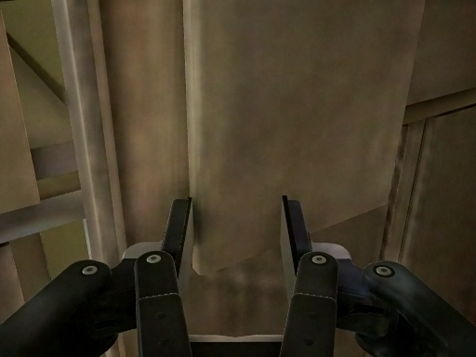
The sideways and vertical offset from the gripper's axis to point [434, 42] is 5.8 inches right and 1.1 inches up.
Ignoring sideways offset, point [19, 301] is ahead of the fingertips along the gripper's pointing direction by 2.2 inches.
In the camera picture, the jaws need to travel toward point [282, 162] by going up.
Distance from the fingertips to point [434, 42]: 10.1 inches.
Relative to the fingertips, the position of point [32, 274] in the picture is lower.
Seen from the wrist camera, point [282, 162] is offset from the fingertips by 0.7 inches right.
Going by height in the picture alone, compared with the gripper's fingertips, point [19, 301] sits lower.
